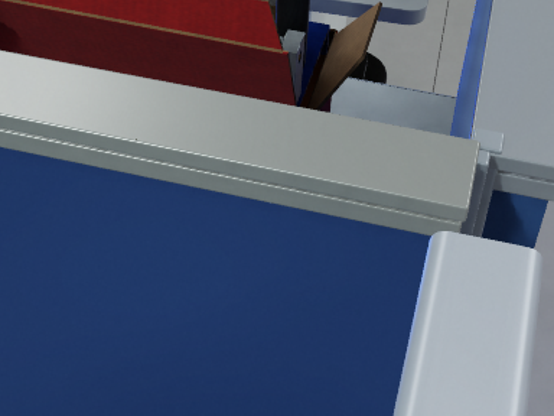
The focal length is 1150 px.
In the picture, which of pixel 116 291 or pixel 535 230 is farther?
pixel 116 291

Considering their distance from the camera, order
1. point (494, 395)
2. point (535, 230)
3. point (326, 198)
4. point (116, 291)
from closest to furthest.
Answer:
point (494, 395) < point (326, 198) < point (535, 230) < point (116, 291)

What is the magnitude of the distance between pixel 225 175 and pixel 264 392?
10.6 centimetres

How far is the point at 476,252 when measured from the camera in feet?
1.051

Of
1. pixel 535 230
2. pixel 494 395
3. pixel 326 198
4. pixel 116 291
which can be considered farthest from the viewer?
pixel 116 291

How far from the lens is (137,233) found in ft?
1.291

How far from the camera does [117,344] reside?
0.437 metres

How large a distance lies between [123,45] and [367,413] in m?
0.367

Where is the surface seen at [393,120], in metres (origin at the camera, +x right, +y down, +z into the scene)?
(0.106, -0.080, 1.055)

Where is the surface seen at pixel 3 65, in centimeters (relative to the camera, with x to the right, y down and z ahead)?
(-9.2, -4.8, 38.6)

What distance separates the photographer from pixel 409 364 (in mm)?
294

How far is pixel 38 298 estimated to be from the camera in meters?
0.431

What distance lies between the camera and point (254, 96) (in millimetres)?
746

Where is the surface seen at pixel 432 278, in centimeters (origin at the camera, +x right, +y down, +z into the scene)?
(4.2, 1.9, 31.3)

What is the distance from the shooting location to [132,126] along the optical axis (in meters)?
0.367

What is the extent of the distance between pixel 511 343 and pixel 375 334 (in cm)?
10.3

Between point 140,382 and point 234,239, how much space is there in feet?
0.313

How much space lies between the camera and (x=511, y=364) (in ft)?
0.961

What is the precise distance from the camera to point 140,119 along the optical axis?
0.369 meters

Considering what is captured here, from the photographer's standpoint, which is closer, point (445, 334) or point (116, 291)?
point (445, 334)

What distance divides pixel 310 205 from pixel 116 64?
418 mm

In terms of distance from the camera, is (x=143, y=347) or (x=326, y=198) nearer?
(x=326, y=198)

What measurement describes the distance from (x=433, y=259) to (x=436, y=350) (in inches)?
1.28
